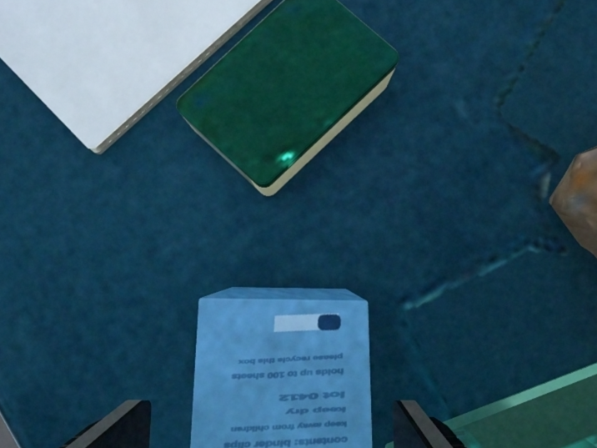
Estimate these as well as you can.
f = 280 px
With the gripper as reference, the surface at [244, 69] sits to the left.
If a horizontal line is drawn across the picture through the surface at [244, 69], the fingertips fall below it.
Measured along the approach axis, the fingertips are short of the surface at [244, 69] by 1.4 in.
